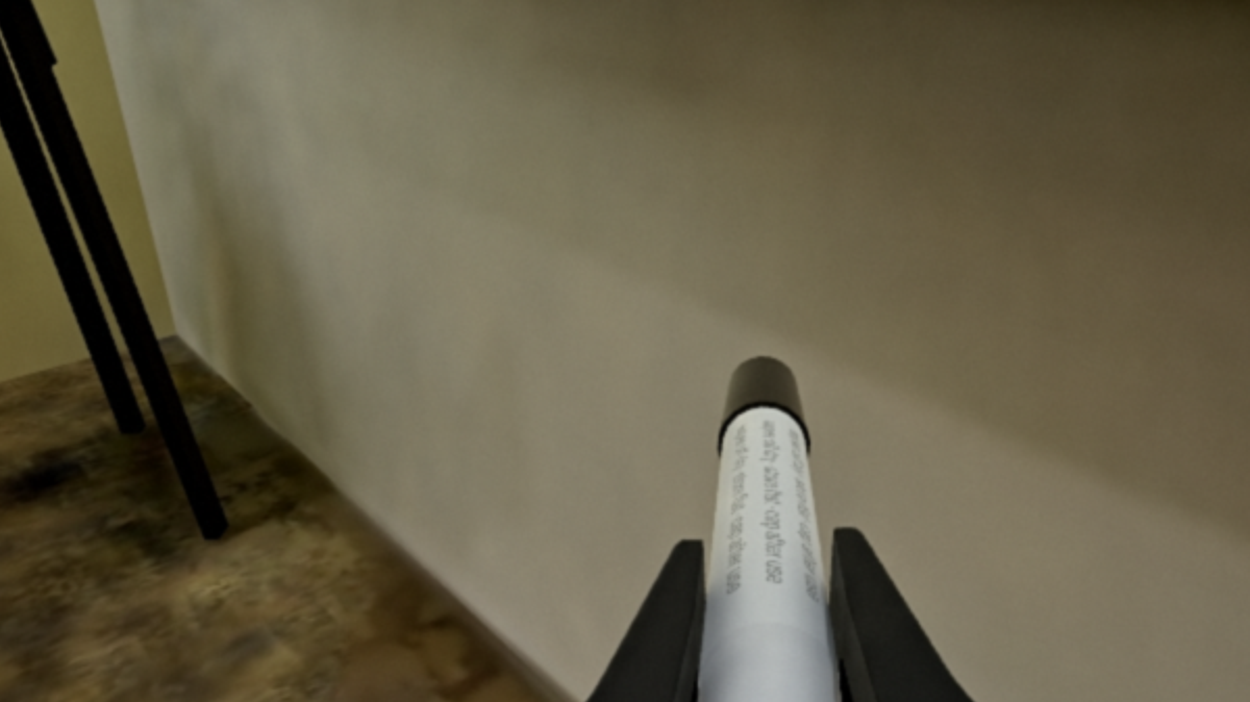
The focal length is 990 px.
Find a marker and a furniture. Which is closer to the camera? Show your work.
Marker: pixel (761, 653), depth ≈ 10.4 cm
Furniture: pixel (34, 69), depth ≈ 109.5 cm
Depths: 10.4 < 109.5
Closer to the camera: marker
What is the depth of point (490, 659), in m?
1.159
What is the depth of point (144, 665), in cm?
114.3
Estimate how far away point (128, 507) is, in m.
1.423
